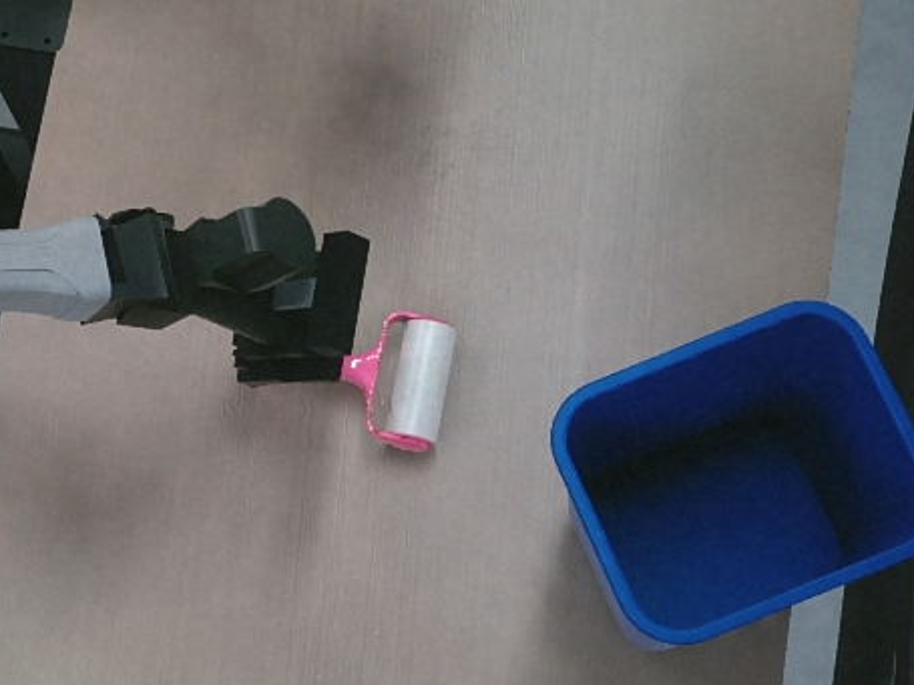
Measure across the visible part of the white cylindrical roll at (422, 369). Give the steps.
True size ≈ 10.3 cm
Opposite edges: (409, 439), (433, 319)
Size in the image = √((433 − 409)² + (439 − 319)²) = 122 px
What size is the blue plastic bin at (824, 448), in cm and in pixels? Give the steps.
True size ≈ 24.6 cm
Opposite edges: (580, 539), (903, 408)
Size in the image = √((903 − 580)² + (539 − 408)²) = 349 px
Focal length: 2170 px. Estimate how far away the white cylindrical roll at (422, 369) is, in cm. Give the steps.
Depth = focal length × true size / size in the image = 2170 × 10.3 / 122 = 183.2 cm
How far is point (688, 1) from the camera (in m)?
1.89
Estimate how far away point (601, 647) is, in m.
1.75
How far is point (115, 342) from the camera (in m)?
1.87
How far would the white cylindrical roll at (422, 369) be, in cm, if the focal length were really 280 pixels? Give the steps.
Depth = focal length × true size / size in the image = 280 × 10.3 / 122 = 23.6 cm
